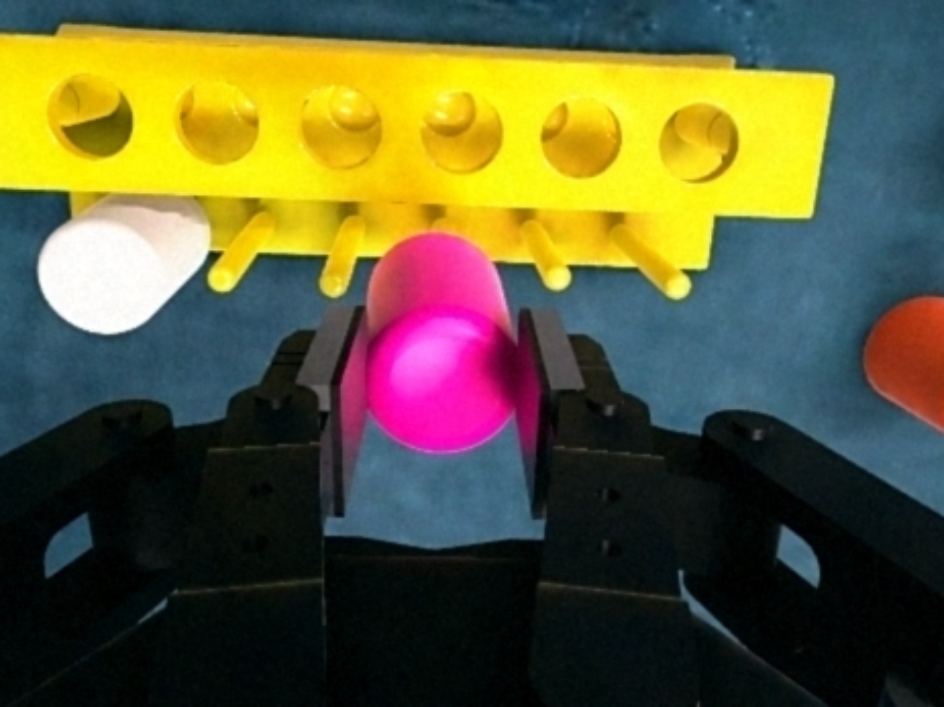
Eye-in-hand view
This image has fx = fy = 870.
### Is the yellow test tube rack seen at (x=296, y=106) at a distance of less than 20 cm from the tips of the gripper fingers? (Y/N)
Y

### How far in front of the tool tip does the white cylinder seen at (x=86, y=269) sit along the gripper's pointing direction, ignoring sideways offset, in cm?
8.2 cm

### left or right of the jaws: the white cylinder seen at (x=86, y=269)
Left

